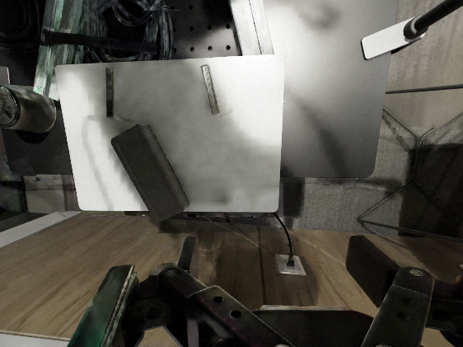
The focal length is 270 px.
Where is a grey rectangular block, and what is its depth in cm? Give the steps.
Position in the image: (155, 170)
Edges: (127, 129), (173, 214)
Apparent size = √((173 - 127)² + (214 - 129)²) = 97 px
Physical size ≈ 12.5 cm
Depth = focal length · physical size / apparent size = 270 · 12.5 / 97 = 34.8 cm
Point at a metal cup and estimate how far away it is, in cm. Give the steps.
Position in the image: (35, 114)
Edges: (14, 129), (21, 85)
Apparent size = √((21 - 14)² + (129 - 85)²) = 45 px
Physical size ≈ 6.3 cm
Depth = focal length · physical size / apparent size = 270 · 6.3 / 45 = 37.8 cm
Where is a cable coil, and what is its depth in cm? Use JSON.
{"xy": [7, 48], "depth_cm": 41.3}
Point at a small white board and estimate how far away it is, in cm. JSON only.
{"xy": [234, 167], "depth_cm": 37.7}
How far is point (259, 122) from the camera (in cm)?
35.6
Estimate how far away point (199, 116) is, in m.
0.361
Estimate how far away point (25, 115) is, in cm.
38.5
